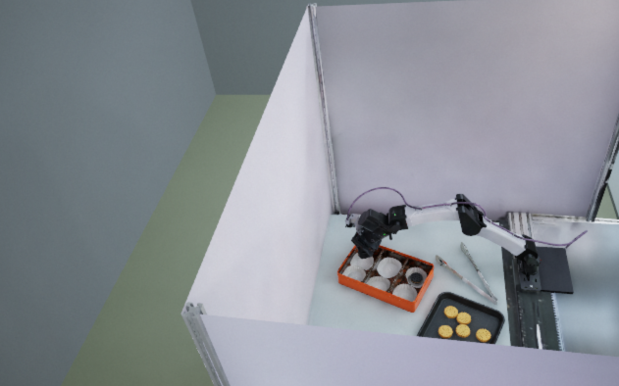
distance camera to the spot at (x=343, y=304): 2.1 m
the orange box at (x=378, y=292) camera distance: 2.0 m
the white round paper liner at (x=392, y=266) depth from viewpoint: 2.2 m
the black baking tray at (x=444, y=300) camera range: 2.0 m
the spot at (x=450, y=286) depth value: 2.1 m
